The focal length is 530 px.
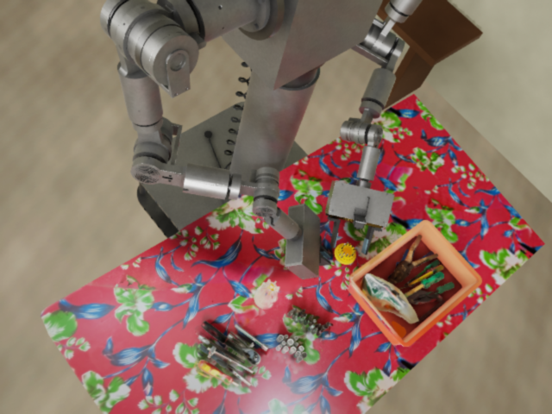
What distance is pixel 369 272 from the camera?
132.3 cm

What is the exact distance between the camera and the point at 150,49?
766 mm

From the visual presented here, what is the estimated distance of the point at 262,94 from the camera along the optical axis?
48.65 inches

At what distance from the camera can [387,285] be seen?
4.075 ft

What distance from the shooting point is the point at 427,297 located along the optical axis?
1312 millimetres

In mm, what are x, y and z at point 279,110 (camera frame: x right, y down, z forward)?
(7, -229, 1260)

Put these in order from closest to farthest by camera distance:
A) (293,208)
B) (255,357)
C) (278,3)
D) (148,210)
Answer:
(278,3) < (255,357) < (293,208) < (148,210)

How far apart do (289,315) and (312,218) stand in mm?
231

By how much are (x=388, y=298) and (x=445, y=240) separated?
23.7 cm

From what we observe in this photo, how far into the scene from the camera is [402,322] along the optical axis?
50.27 inches

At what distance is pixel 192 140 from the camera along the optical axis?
1.808 metres

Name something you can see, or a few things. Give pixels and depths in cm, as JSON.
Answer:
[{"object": "orange plastic tray", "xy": [466, 279], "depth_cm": 133.5}, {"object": "rusty pliers", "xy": [403, 265], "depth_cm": 132.9}, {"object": "yellow bit holder", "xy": [343, 250], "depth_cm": 133.5}]

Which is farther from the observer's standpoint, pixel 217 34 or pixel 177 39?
pixel 217 34

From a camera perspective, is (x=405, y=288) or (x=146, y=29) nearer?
(x=146, y=29)

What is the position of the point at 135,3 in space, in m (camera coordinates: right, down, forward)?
(-0.213, -0.310, 0.803)

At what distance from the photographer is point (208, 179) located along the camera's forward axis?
1.063 meters

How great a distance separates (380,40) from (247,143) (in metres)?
0.429

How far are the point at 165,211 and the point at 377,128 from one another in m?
0.733
